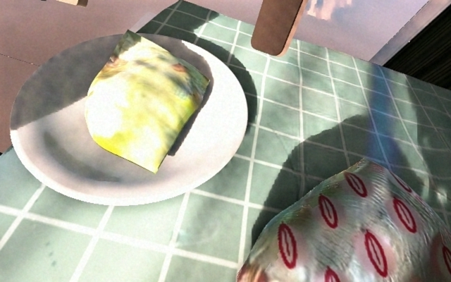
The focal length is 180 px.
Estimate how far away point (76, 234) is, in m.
0.109
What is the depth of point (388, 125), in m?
0.220
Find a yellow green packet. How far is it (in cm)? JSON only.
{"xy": [120, 100], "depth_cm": 13.1}
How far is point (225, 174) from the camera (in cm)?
14.8
